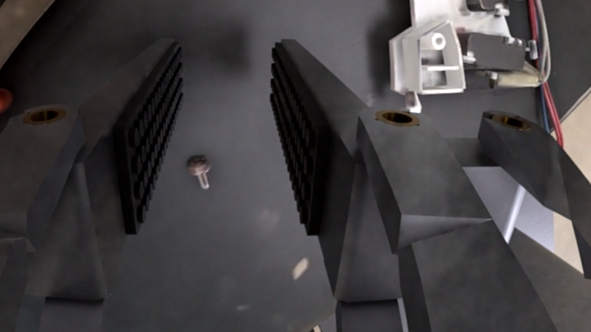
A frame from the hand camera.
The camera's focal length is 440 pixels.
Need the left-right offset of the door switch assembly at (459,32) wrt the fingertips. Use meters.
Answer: It comes to 0.091m to the right.
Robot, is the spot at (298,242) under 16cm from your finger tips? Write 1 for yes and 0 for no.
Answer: 1
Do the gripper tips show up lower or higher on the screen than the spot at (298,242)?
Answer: The gripper tips are higher in the image.
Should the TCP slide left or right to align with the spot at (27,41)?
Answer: Left, no doubt.
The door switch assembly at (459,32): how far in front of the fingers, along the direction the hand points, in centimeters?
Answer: The door switch assembly at (459,32) is 2.6cm ahead.
